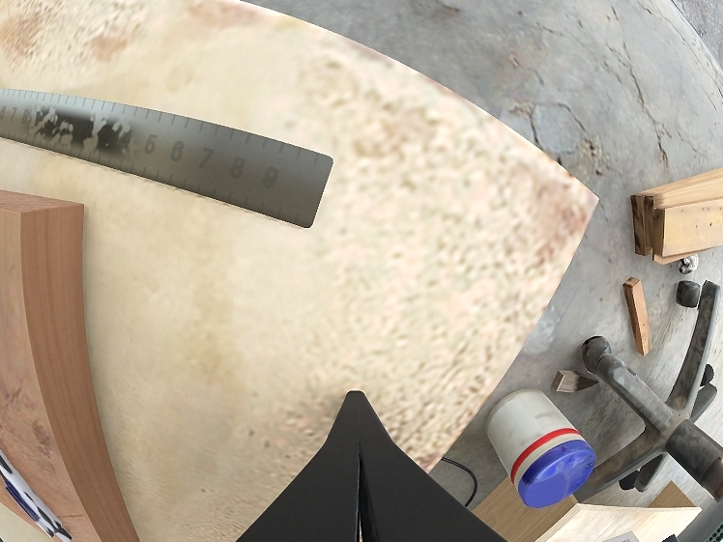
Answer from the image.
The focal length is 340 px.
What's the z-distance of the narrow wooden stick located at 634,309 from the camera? roughly 470 mm
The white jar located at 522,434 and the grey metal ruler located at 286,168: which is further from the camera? the white jar
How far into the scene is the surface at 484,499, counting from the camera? roughly 578 mm
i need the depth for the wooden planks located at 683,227 roughly 381 mm
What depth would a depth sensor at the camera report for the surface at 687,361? roughly 426 mm
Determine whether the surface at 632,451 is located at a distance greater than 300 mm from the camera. yes
